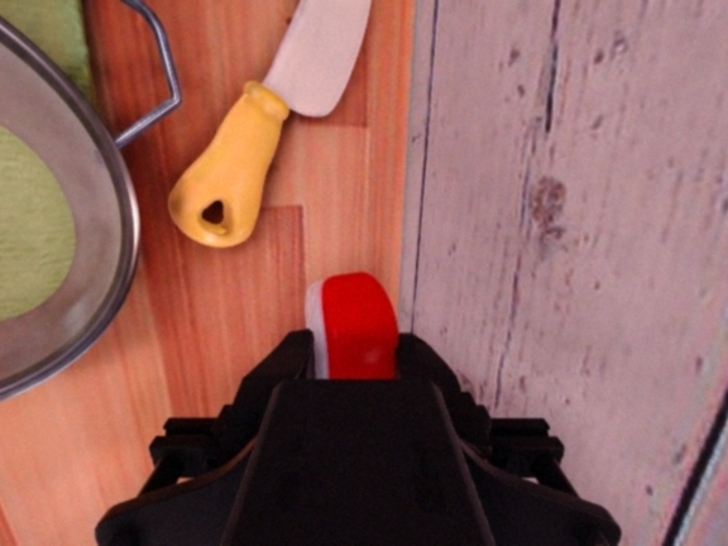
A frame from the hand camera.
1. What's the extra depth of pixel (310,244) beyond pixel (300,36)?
The camera's distance to pixel (310,244) is greater than its distance to pixel (300,36) by 31 mm.
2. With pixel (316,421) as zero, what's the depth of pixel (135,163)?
Pixel (135,163) sits deeper in the scene than pixel (316,421), by 62 mm.
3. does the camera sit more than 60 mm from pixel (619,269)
yep
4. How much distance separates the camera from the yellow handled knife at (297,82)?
From where the picture was taken, the yellow handled knife at (297,82) is about 119 mm away.
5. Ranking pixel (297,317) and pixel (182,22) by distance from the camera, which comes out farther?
Between pixel (297,317) and pixel (182,22), the one lying at greater depth is pixel (297,317).
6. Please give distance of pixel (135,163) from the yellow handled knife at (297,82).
Measured point to point, pixel (135,163) and the yellow handled knife at (297,82) are 61 mm apart.
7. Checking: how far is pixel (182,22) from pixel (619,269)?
The direct distance between pixel (182,22) and pixel (619,269) works out to 143 mm.
